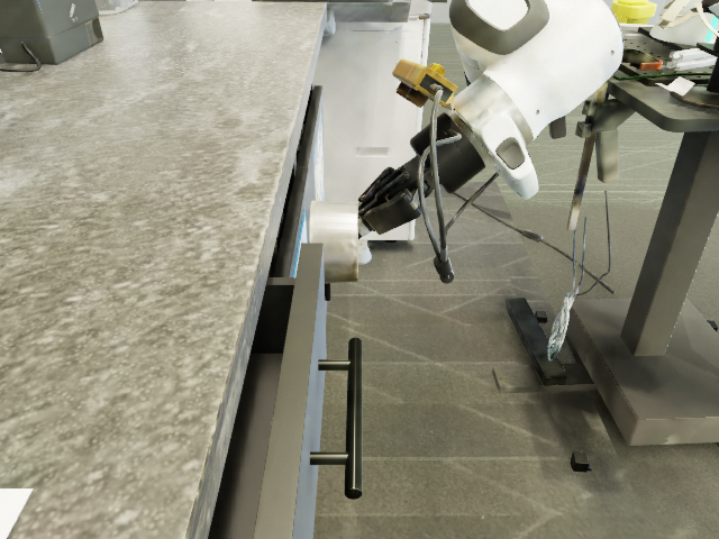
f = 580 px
### depth from camera for the bin cabinet door located at 315,127
(in centimeters)
Its depth is about 115 cm.

### Find the difference in distance from the camera, pixel 144,24 versus pixel 66,171. (in centimeters)
Around 53 cm, I think.

### I need the actual distance from pixel 144,24 to the bin cabinet door located at 315,127, not the on-screen one. (in centimeters)
Straight line: 37 cm.

### Next: pixel 374,134 or pixel 677,166, which is closer to the camera?
pixel 677,166

### What's the camera depth reading for pixel 345,317, in centimeters?
The camera is 174 cm from pixel 345,317.

### Compute the depth of pixel 342,519 in camera coordinates. (in centimeters)
Approximately 120 cm.

